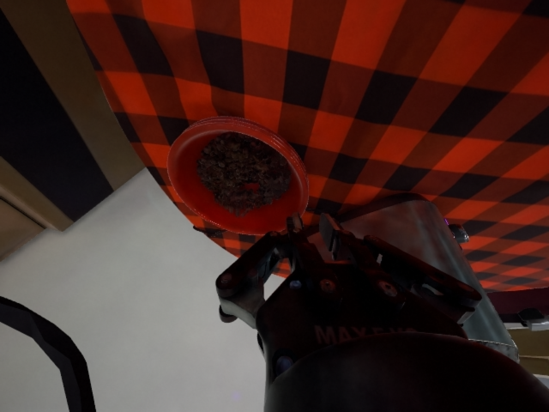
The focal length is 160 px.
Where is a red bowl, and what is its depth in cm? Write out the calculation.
Location: (185, 143)
Edges: (171, 145), (304, 211)
Span in pixels = √((304 - 171)² + (211 - 145)²) = 148 px
Real span ≈ 15.2 cm
Depth = focal length × real span / span in pixels = 160 × 15.2 / 148 = 16.4 cm
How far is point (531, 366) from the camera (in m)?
0.589
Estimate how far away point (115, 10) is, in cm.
13.7
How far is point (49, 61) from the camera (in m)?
0.345
